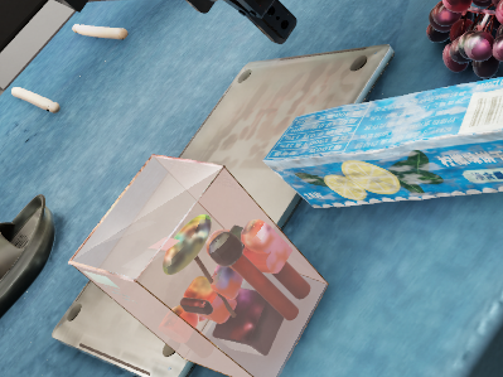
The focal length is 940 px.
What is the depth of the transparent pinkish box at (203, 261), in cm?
56.2
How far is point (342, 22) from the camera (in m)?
0.824
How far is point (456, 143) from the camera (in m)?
0.510
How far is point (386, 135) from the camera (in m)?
0.553
